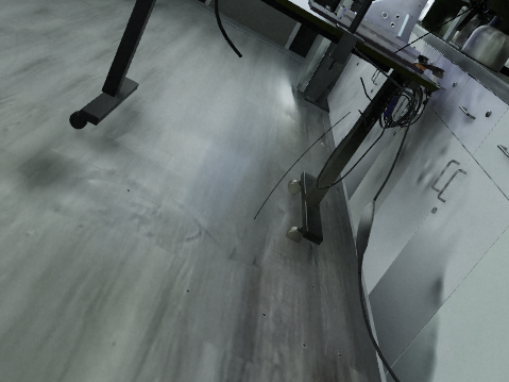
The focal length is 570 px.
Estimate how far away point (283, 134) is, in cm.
337.3
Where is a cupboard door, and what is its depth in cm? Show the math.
Location: (456, 217)
Endpoints: (375, 327), (495, 183)
Apparent size = √((495 - 375)² + (327 - 183)²) = 187 px
Real size ≈ 54.7 cm
Distance = focal length · real size / apparent size = 570 · 54.7 / 187 = 166.7 cm
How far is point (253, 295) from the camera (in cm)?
177.5
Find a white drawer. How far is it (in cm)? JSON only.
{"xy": [476, 115], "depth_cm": 175.4}
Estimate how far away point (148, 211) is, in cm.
189.5
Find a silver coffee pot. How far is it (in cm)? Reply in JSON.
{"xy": [484, 50], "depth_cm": 208.8}
